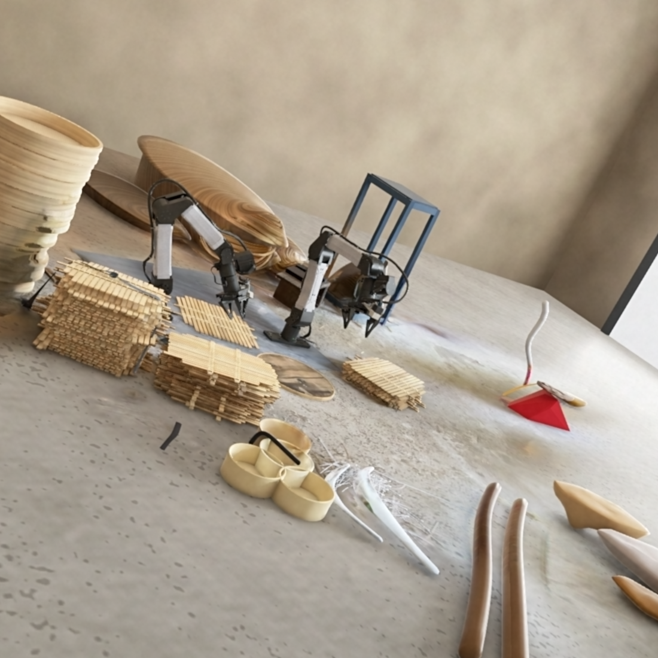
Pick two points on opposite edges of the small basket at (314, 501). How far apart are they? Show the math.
Real size ≈ 14.9 cm
Opposite edges: (278, 481), (328, 507)
Apparent size = sqrt((328 - 278)^2 + (507 - 481)^2) = 56 px
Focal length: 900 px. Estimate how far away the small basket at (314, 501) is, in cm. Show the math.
Depth = focal length * real size / apparent size = 900 * 14.9 / 56 = 239.5 cm
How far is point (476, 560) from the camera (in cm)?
247.9
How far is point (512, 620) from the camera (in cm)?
224.9
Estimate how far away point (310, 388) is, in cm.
315.5
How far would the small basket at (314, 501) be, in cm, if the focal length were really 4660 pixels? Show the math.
Depth = focal length * real size / apparent size = 4660 * 14.9 / 56 = 1239.9 cm
